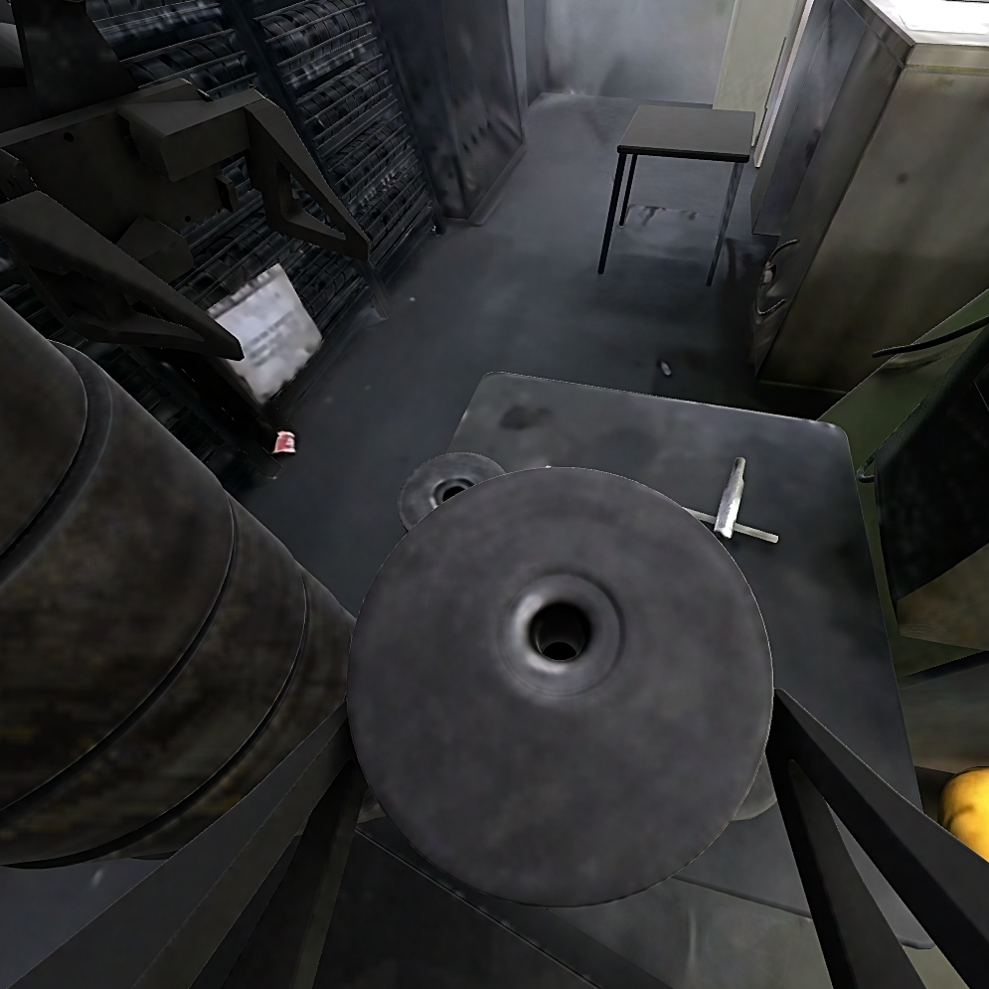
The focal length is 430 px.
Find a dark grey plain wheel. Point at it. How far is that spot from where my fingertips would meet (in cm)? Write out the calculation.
Where the fingertips would meet: at (569, 703), depth ≈ 11.2 cm
Dark grey plain wheel: at (466, 624), depth ≈ 10.3 cm
Forward = object depth − fingertip depth = 10.3 − 11.2 = -0.9 cm
Right of the fingertips ≈ -2.5 cm
Down from the fingertips ≈ -2.3 cm
Straight-line distance = √(forward² + right² + down²) = √((-0.9)² + (-2.5)² + (-2.3)²) = 3.5 cm
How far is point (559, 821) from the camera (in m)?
0.082
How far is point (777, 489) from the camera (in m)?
0.429
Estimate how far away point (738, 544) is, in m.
0.394
